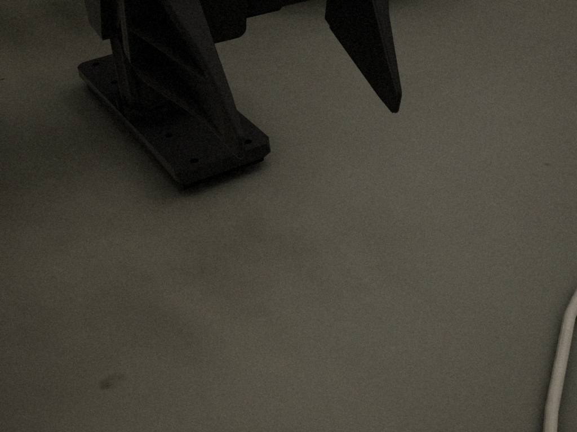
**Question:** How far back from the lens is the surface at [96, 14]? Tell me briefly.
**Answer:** Roughly 542 mm.

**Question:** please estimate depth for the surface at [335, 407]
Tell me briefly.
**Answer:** I'd say 394 mm.

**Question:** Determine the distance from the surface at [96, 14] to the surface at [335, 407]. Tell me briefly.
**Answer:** I'd say 306 mm.

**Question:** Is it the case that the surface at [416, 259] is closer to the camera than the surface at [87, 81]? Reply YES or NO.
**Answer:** YES

